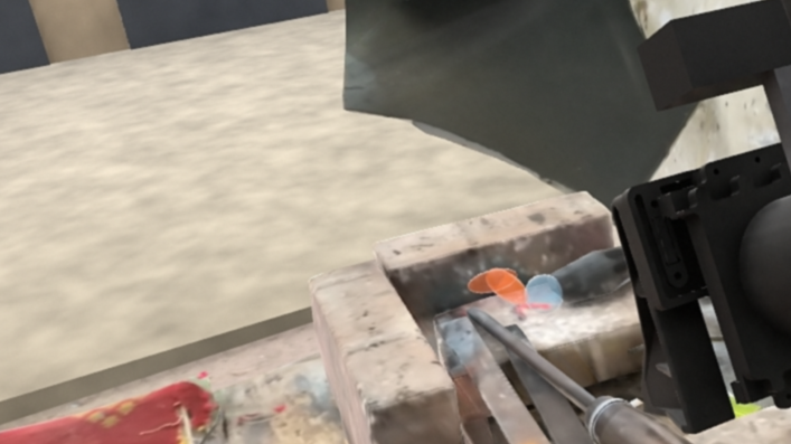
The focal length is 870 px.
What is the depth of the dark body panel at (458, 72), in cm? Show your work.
Physical size ~ 32.6 cm
Edges: (342, 97), (643, 33)
Size in pixels = sqrt((643 - 342)**2 + (97 - 33)**2) = 308 px
Distance from the camera = focal length * physical size / size in pixels = 870 * 32.6 / 308 = 92.1 cm
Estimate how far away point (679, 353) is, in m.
0.35
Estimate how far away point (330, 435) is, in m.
0.68
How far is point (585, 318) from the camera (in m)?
0.68
